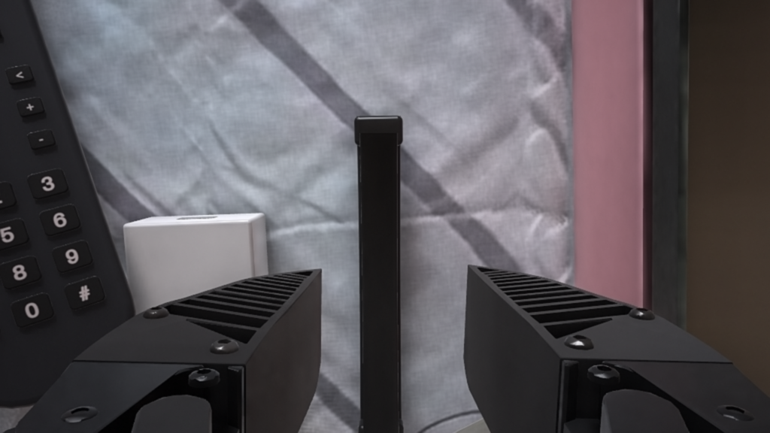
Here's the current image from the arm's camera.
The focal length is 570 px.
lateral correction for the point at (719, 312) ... Right
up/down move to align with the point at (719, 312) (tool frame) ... 11 mm down
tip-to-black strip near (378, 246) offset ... 4 mm left, 12 mm up, 40 mm forward
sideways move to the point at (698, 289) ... 98 mm right
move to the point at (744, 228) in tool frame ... 112 mm right, 16 mm up, 47 mm forward
